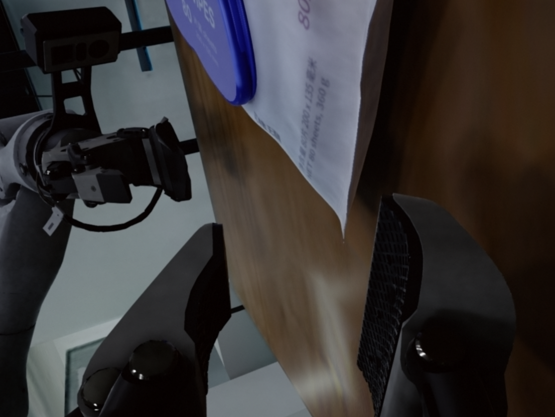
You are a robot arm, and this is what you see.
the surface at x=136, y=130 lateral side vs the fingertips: left
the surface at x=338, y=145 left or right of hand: right
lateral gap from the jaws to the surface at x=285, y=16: 0.6cm left
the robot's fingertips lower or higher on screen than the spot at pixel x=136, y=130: lower
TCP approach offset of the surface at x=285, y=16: 7.5cm
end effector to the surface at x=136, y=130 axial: 25.0cm
